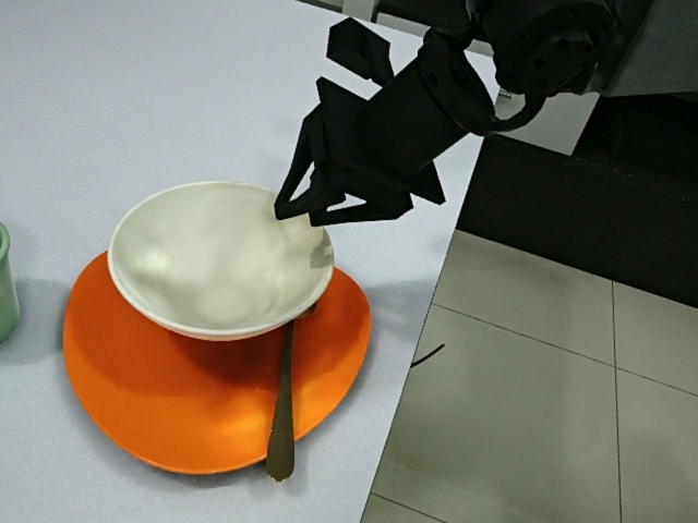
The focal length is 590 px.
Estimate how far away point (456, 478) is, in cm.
125.7
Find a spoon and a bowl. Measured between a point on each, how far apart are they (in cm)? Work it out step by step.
Spoon: pixel (278, 467), depth ≈ 38.7 cm
Bowl: pixel (203, 244), depth ≈ 51.5 cm
Offset across the image ≈ 17.0 cm
Depth offset = 51.5 − 38.7 = 12.8 cm
Total distance = √(offset across the image² + depth offset²) = √(17.0² + 12.8²) = 21.3 cm
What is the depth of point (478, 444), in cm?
132.9
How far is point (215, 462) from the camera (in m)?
0.386
